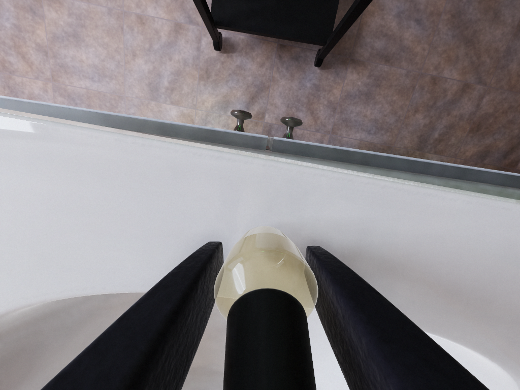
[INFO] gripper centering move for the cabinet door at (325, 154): Right by 6.9 centimeters and up by 2.6 centimeters.
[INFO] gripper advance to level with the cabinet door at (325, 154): 15.0 centimeters.
